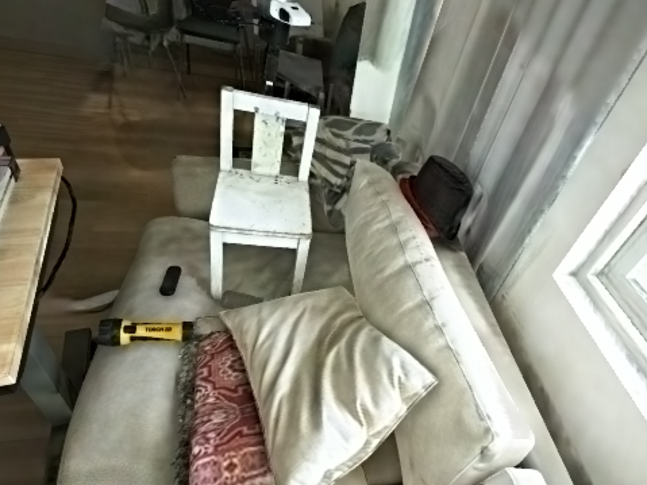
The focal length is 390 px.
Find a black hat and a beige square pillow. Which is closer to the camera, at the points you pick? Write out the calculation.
Black hat: pixel (450, 193), depth ≈ 103.9 cm
Beige square pillow: pixel (311, 377), depth ≈ 78.6 cm
Compare the depths: 78.6 < 103.9
Closer: beige square pillow
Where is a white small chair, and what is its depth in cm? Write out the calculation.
Pixel: (250, 195)
Edges: (214, 192), (309, 199)
Size in the image = √((309 - 214)² + (199 - 192)²) = 95 px
Actual size ≈ 26.6 cm
Depth = focal length · actual size / size in the image = 390 · 26.6 / 95 = 109.2 cm
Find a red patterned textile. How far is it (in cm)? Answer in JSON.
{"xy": [218, 454], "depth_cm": 73.9}
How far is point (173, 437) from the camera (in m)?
0.87
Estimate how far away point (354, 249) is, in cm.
107.5
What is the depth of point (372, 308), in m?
0.93
